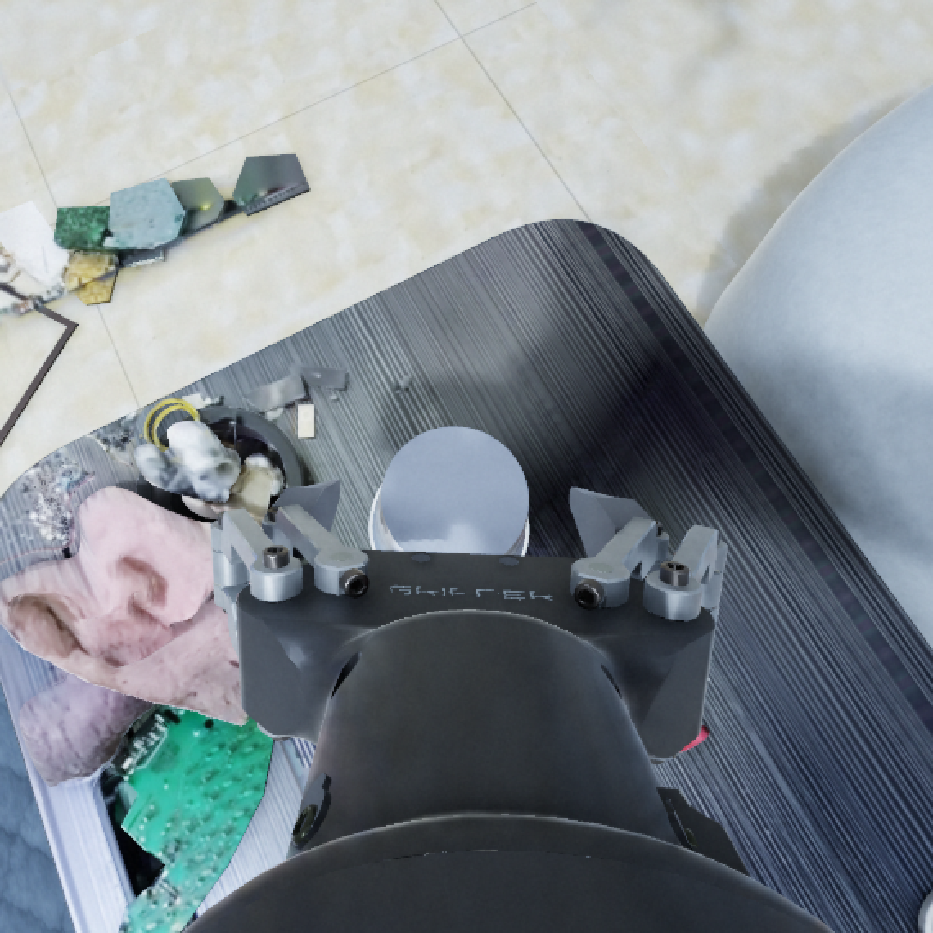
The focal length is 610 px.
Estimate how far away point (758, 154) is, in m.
0.648
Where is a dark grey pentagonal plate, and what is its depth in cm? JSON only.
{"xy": [256, 184], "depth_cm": 66.9}
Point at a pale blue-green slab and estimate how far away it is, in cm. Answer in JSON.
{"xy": [130, 221], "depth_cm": 65.6}
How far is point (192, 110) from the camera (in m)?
0.705
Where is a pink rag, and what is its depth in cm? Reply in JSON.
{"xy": [166, 629], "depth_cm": 26.9}
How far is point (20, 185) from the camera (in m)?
0.691
